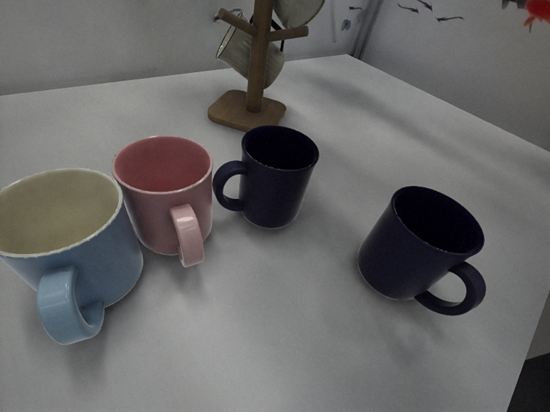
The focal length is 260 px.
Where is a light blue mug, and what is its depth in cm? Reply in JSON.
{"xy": [60, 224], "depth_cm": 22.5}
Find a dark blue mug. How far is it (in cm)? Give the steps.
Pixel: (288, 162)
Endpoints: (244, 216), (289, 128)
Span in the image = √((289 - 244)² + (216 - 128)²) = 99 px
Actual span ≈ 11.3 cm
Distance = focal length × actual span / span in the image = 260 × 11.3 / 99 = 29.7 cm
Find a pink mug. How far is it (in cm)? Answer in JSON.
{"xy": [158, 184], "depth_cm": 28.2}
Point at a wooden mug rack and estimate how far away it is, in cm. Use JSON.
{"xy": [225, 109], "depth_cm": 46.8}
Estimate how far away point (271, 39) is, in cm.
39.2
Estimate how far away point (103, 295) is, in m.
0.21
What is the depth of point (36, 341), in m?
0.20
